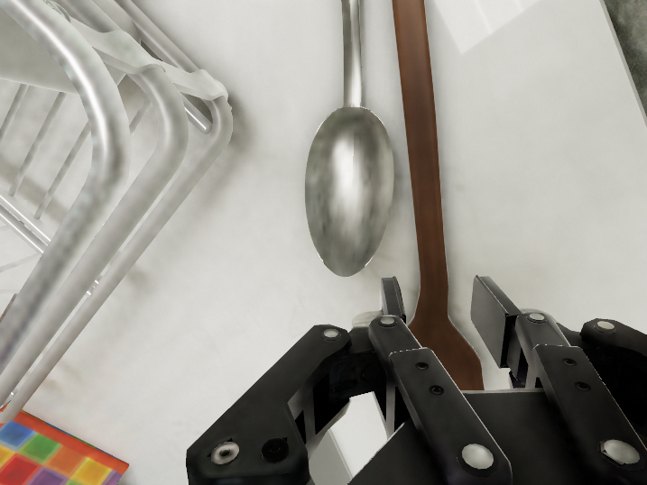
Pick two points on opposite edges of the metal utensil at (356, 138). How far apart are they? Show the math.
Real size ≈ 4.0 cm
Edge pixels: (313, 138), (389, 138)
Size in the image = 389 − 313 = 76 px
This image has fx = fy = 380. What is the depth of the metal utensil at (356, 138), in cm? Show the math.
Distance = focal length × real size / size in the image = 380 × 4.0 / 76 = 20.0 cm
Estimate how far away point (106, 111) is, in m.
0.091
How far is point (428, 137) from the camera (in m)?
0.192
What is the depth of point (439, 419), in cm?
7.6
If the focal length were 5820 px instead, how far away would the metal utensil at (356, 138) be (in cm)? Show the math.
Distance = focal length × real size / size in the image = 5820 × 4.0 / 76 = 306.3 cm
